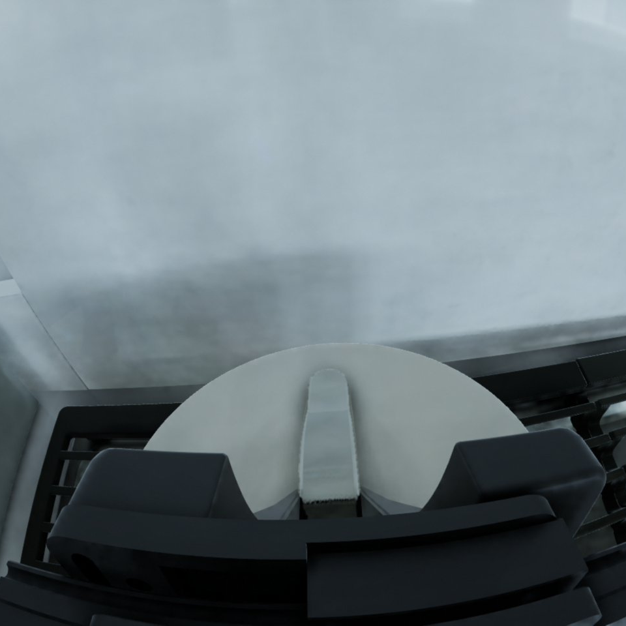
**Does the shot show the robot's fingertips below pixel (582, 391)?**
yes

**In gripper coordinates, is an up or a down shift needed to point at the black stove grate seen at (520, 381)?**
down

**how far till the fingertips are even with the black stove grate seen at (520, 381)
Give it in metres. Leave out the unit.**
0.166

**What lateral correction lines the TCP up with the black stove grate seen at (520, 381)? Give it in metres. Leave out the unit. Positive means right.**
+0.181

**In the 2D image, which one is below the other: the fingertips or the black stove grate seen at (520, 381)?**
the fingertips

